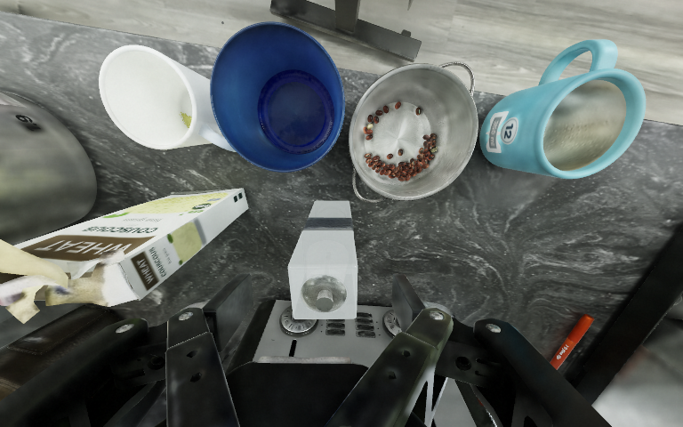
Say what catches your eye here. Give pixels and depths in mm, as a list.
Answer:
- turquoise mug (541, 117): 168 mm
- blue plastic cup (289, 113): 186 mm
- silver metal pot (459, 133): 219 mm
- red marker (560, 358): 366 mm
- salt mill (330, 251): 153 mm
- white cup (140, 88): 185 mm

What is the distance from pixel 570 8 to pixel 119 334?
5.319ft

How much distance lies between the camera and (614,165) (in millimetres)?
264

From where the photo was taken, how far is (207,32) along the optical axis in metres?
0.914

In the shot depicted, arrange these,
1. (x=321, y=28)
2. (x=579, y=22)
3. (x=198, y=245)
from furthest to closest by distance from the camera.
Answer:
(x=579, y=22) → (x=321, y=28) → (x=198, y=245)

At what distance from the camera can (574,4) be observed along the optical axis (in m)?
0.889

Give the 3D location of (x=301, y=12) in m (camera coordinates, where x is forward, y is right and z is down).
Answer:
(0.822, -0.159, -0.791)

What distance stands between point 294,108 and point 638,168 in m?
0.428

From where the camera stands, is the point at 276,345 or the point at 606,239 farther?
the point at 606,239

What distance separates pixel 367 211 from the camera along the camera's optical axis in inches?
11.14

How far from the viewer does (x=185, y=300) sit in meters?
0.332

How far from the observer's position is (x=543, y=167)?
0.180 meters

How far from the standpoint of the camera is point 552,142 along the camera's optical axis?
0.229 meters

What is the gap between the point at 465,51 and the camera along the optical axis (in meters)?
0.943

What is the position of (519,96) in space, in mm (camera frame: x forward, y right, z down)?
(202, 172, -113)

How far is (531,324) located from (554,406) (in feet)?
1.409

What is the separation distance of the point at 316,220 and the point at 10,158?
0.287 metres

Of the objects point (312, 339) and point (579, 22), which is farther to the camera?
point (579, 22)
